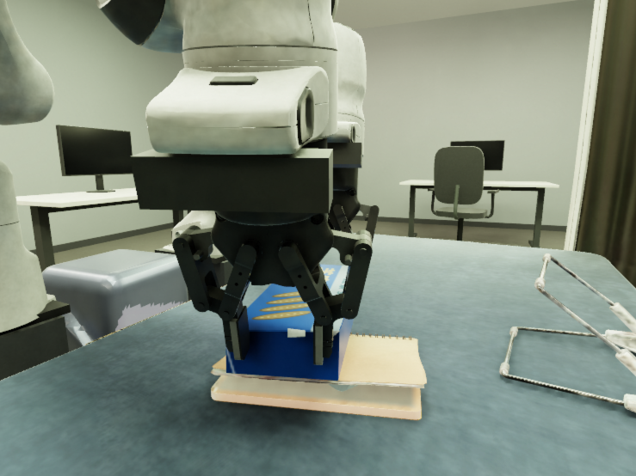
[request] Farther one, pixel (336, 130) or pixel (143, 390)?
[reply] Pixel (143, 390) lies farther out.
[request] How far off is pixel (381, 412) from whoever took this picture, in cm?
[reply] It's roughly 34.9 centimeters from the lens.
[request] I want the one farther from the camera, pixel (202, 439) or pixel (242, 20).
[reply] It's pixel (202, 439).
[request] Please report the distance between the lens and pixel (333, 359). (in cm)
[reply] Depth: 30.8 centimeters.
